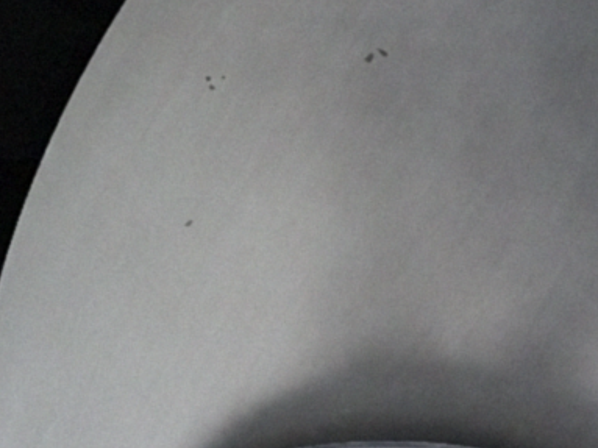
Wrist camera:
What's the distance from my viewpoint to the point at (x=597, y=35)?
11.0 centimeters
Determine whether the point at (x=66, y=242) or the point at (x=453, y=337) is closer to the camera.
the point at (x=453, y=337)
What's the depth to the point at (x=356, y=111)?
12.6 centimeters
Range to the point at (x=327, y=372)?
12.9 centimeters
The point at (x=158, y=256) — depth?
13.9 centimeters
